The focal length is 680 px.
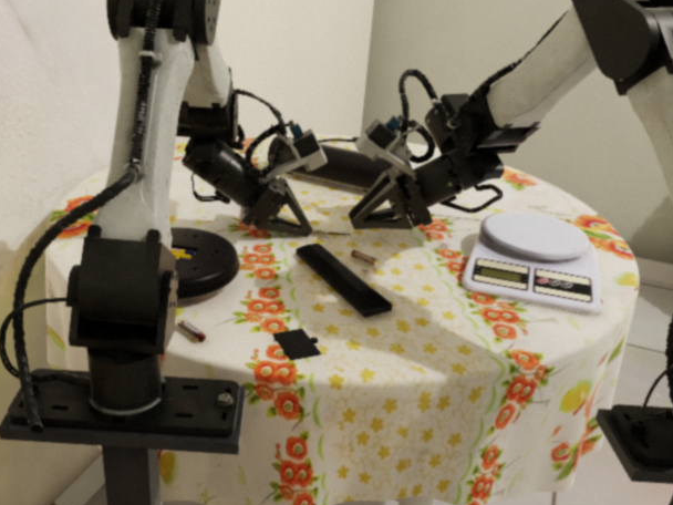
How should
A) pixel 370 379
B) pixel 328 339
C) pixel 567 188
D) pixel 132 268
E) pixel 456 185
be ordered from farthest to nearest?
1. pixel 567 188
2. pixel 456 185
3. pixel 328 339
4. pixel 370 379
5. pixel 132 268

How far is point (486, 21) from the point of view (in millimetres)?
2376

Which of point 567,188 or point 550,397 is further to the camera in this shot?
point 567,188

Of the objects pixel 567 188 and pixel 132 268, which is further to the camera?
pixel 567 188

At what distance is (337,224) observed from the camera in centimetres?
102.5

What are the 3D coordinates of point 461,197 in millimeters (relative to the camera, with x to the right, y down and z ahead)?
(203, -91, 1164)

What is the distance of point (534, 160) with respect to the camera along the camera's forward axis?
2503 mm

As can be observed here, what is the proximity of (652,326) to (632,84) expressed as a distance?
176.0cm

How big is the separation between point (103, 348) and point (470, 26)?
2.13 meters

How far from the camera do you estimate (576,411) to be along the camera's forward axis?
2.722 ft

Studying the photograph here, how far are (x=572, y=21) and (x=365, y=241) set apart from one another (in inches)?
15.23

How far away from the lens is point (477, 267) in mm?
896

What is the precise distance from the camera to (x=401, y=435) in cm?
71.8

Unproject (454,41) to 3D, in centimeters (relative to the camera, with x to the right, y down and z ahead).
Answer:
(40.1, -73.0, 243.5)

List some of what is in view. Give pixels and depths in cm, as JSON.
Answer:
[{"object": "long black bar", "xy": [373, 306], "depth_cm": 79.4}, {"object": "black battery cover", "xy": [299, 349], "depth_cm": 71.7}, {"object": "white kitchen scale", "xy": [563, 253], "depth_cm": 91.1}]

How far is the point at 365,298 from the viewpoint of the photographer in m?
0.80

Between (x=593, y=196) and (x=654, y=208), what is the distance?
190mm

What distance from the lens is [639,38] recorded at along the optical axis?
633mm
